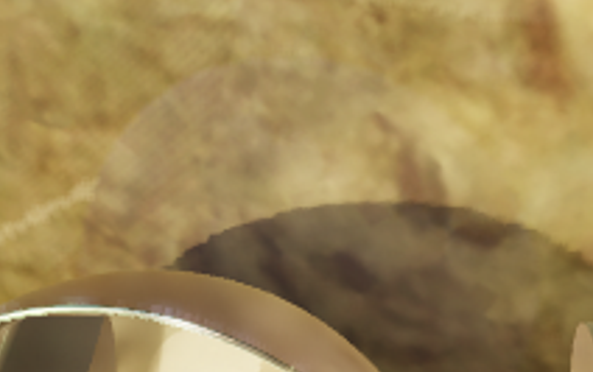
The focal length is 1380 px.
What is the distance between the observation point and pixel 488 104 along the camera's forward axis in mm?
264

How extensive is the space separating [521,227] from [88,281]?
8.6 cm

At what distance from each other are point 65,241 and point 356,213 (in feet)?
0.222

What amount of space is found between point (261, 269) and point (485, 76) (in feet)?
0.219

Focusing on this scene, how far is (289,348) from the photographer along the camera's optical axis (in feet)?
0.772

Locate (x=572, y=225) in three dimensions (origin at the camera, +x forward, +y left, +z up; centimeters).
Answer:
(27.1, -5.4, -0.8)

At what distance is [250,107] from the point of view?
0.912 ft

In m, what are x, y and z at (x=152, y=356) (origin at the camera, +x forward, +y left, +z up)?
(0.311, 0.032, -0.038)

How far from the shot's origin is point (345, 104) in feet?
0.892

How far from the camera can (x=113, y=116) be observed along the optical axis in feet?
0.942

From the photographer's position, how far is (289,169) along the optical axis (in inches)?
11.10

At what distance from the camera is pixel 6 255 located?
0.311 m

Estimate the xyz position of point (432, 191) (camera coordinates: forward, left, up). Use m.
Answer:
(0.276, -0.027, -0.001)

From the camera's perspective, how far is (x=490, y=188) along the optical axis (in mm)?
272

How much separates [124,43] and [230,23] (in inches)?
0.93

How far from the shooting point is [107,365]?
0.282ft
